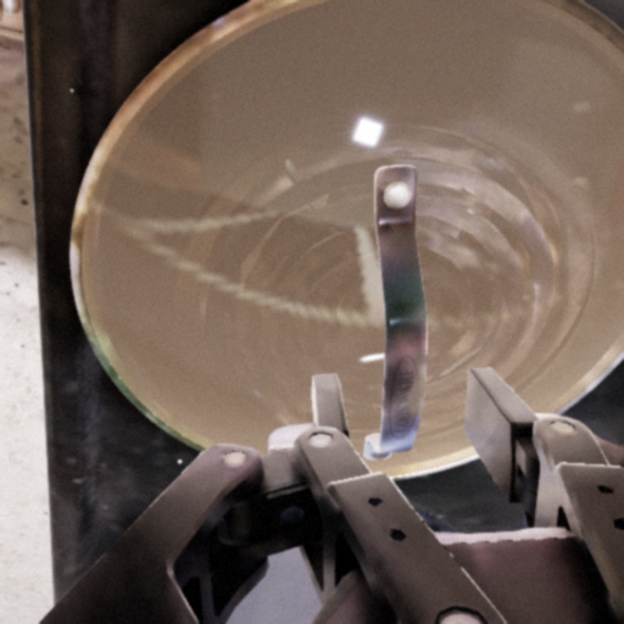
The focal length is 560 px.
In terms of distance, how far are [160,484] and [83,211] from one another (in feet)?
0.563

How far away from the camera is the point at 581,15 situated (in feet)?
0.549

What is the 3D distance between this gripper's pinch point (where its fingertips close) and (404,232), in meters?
0.054

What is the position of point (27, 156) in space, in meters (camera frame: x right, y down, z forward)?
(-0.121, -0.066, 0.239)

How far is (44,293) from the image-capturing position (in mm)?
218

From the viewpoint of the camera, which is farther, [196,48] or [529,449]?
[196,48]

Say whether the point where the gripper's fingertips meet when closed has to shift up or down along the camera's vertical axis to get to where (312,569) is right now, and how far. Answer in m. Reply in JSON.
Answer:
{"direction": "down", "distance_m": 0.025}

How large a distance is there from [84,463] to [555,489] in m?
0.243

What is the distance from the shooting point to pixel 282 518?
0.119 metres

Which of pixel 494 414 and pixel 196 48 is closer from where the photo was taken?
pixel 494 414

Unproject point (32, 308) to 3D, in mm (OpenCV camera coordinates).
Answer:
(-142, -2, 284)

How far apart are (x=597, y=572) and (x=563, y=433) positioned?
0.151 ft

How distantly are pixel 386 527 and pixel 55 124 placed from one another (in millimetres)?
162

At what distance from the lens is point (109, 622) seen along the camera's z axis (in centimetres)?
7.5

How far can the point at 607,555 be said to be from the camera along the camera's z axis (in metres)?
0.079

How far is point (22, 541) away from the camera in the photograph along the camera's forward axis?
0.402 meters

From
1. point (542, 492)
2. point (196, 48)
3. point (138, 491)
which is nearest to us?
point (542, 492)

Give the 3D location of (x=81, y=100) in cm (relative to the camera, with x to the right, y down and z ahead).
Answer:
(-7.3, -6.7, 17.7)

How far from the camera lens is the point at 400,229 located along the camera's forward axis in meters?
0.179

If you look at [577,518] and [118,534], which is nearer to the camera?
[577,518]

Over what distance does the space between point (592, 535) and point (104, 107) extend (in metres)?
0.181

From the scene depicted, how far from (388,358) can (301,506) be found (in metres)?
0.070

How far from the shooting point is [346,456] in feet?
0.370

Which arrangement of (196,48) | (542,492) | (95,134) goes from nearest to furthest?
(542,492) < (196,48) < (95,134)

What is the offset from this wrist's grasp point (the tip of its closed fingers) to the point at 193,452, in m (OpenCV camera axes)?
(-0.088, 0.046, 0.123)

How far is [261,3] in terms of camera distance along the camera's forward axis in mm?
159

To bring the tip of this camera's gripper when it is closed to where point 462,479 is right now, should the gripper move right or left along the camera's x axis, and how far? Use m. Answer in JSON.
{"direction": "right", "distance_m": 0.060}
